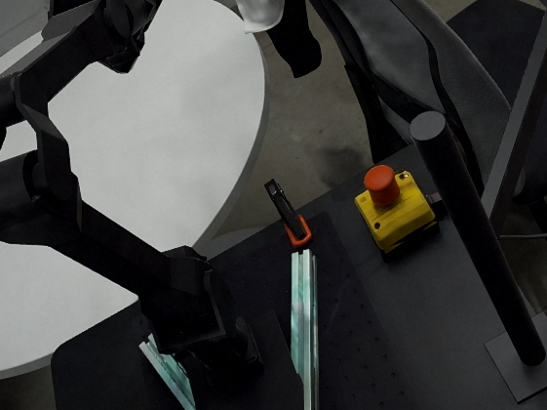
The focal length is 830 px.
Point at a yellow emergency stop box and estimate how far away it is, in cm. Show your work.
Position in the image: (391, 195)
Edge pixels: (364, 223), (424, 192)
Size in pixels = √((424 - 364)² + (223 - 192)²) = 68 px
Real size ≈ 8.2 cm
Distance from the camera = focal length × real size / size in pixels = 830 × 8.2 / 68 = 100.1 cm
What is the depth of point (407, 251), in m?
1.023
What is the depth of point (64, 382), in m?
1.116
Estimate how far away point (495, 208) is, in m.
0.716
